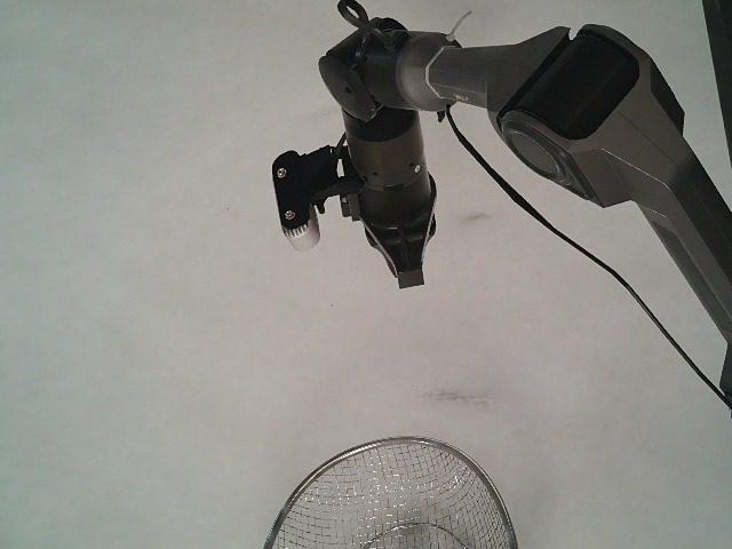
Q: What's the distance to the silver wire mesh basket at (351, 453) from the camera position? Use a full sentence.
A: In camera coordinates, the silver wire mesh basket at (351, 453) has a depth of 2.24 meters.
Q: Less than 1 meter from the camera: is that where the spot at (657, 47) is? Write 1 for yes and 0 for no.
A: 0
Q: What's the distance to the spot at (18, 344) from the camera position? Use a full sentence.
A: The distance from the camera to the spot at (18, 344) comes out to 2.52 meters.
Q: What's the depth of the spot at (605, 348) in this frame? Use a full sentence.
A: The distance between the lens and the spot at (605, 348) is 2.30 meters.
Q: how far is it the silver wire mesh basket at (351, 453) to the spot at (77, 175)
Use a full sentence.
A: The actual distance between the silver wire mesh basket at (351, 453) and the spot at (77, 175) is close to 0.51 meters.
